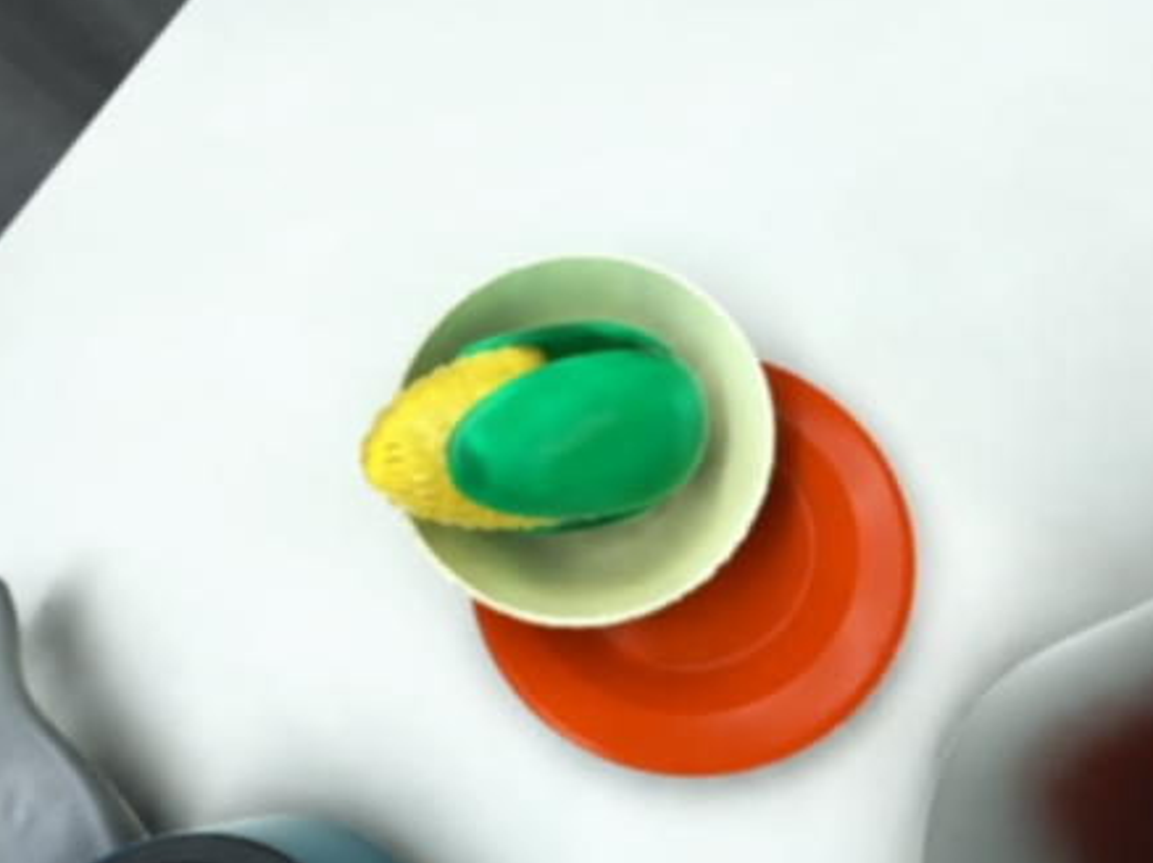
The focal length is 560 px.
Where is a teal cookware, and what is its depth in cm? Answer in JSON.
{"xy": [30, 788], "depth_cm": 12.7}
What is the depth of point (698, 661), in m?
0.125
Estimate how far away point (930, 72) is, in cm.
19.0
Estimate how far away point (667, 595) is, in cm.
10.7
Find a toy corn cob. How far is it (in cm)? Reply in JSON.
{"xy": [501, 459], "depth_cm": 9.7}
